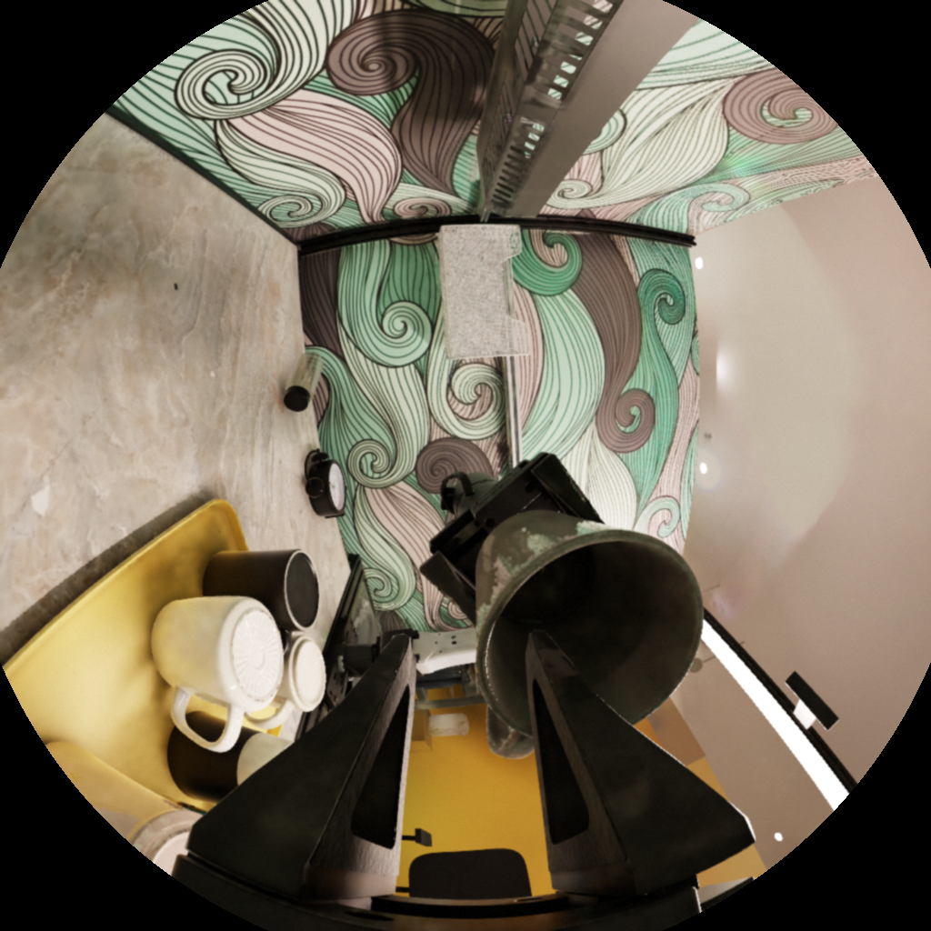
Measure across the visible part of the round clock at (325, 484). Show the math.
Physical size: about 11.9 cm
Opposite edges: (325, 452), (325, 518)
Size in the image = 518 - 452 = 66 px
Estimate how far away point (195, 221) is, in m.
0.232
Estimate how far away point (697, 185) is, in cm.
37.8
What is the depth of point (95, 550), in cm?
13.6
